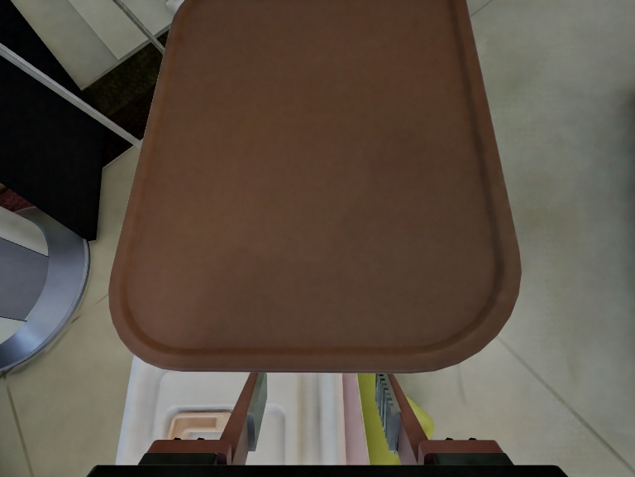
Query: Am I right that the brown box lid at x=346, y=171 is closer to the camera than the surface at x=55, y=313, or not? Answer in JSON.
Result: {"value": true}
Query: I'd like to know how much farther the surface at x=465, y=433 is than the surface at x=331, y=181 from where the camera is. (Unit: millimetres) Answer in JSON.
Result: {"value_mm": 393}
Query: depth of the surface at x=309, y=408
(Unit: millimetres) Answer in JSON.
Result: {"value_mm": 307}
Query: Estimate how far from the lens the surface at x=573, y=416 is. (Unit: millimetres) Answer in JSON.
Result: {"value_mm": 540}
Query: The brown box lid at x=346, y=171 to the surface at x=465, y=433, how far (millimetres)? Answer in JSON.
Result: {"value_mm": 554}
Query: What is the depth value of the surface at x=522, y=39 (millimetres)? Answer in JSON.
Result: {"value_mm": 817}
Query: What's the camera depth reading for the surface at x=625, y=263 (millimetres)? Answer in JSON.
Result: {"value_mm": 604}
